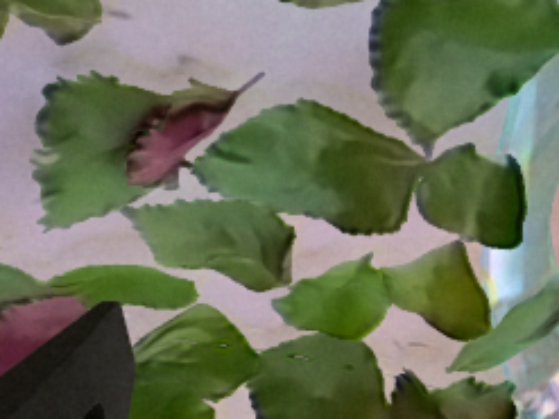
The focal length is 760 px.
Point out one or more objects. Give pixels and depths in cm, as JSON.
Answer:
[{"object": "broad green leaf", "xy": [476, 57], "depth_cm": 22.4}, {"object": "small dark leaf", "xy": [480, 207], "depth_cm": 28.8}, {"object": "dark round leaf", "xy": [338, 402], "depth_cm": 42.1}, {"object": "small olive leaf", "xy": [428, 277], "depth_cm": 33.6}, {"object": "large oval leaf", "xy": [354, 175], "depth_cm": 28.9}]

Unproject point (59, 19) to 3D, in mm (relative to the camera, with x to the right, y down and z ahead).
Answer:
(-64, -56, 226)

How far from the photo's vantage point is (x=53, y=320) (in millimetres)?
376

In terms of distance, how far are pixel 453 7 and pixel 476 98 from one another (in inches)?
1.68

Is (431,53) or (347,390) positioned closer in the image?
(431,53)

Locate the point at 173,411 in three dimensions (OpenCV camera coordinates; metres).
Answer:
(-0.053, 0.102, 0.402)

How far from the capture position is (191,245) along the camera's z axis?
327mm

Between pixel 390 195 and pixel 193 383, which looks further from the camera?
pixel 193 383

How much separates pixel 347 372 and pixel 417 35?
0.788 feet

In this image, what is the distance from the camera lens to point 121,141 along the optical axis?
0.270 meters

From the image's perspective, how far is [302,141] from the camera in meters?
0.275

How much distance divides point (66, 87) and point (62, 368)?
0.172m

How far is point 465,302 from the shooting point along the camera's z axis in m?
0.335

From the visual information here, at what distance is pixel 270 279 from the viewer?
1.142 feet

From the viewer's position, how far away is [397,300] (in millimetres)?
369

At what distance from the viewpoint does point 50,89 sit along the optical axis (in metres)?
0.257

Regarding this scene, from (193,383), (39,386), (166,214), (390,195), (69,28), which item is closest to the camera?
(39,386)

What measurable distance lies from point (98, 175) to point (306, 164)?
0.247ft
